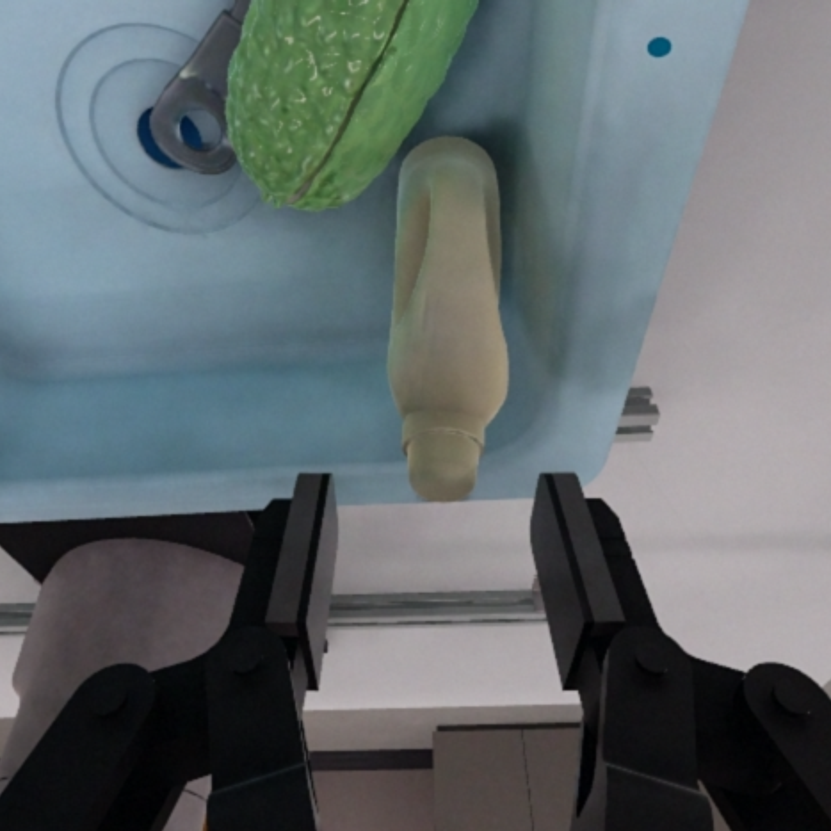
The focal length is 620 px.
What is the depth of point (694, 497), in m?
0.37
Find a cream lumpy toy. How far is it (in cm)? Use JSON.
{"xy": [427, 387], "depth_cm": 13.9}
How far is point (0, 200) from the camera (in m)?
0.19
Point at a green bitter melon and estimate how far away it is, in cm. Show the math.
Location: (292, 96)
Opposite edges: (234, 51), (348, 108)
Apparent span = √((348 − 234)² + (108 − 51)²) = 127 px
Actual span ≈ 2.9 cm
Distance from the camera = focal length × actual span ÷ apparent span = 620 × 2.9 ÷ 127 = 14.2 cm
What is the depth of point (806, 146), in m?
0.22
